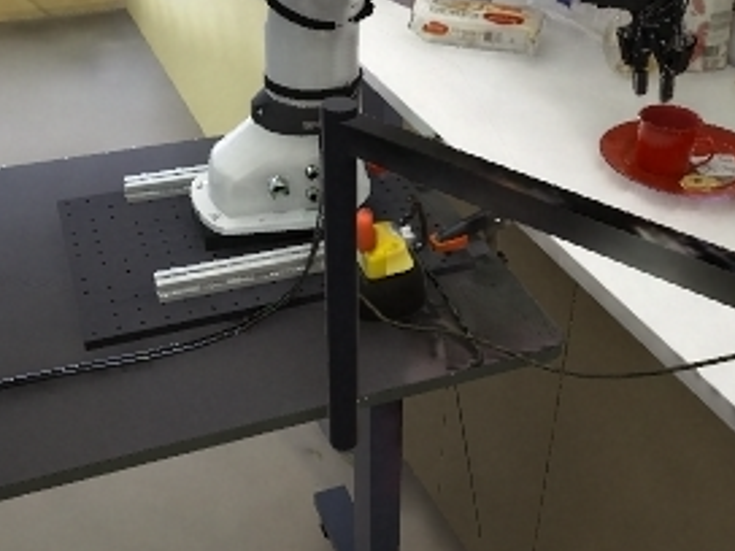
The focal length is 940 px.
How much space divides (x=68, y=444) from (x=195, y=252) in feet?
1.024

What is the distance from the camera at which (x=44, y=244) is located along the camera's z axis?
3.829ft

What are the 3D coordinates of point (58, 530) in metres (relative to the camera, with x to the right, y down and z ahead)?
(-0.632, 0.518, 1.975)

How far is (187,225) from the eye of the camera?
3.890ft

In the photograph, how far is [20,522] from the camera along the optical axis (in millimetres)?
1991

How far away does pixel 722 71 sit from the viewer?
172.8cm

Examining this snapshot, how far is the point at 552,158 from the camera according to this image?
142.9cm

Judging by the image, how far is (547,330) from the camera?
41.12 inches

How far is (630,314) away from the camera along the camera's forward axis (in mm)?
1116

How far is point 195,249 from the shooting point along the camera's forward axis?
1142 millimetres

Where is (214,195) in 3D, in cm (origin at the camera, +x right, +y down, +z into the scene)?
(-18.3, -9.7, 112.9)
